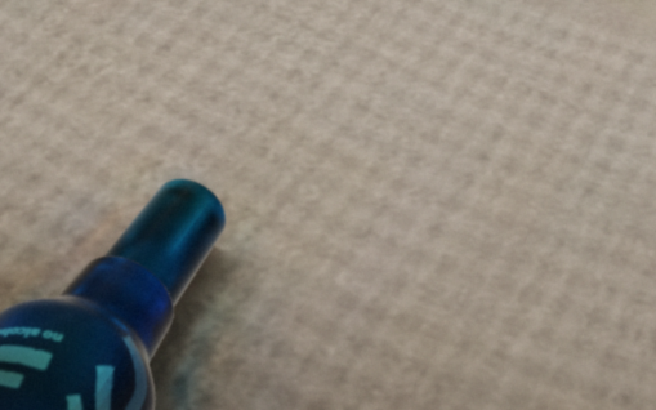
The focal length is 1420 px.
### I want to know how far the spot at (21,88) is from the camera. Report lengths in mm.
~407 mm.

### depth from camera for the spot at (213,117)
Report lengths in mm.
~401 mm.

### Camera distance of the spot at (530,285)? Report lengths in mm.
~356 mm.

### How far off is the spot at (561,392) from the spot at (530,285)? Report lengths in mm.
~35 mm.

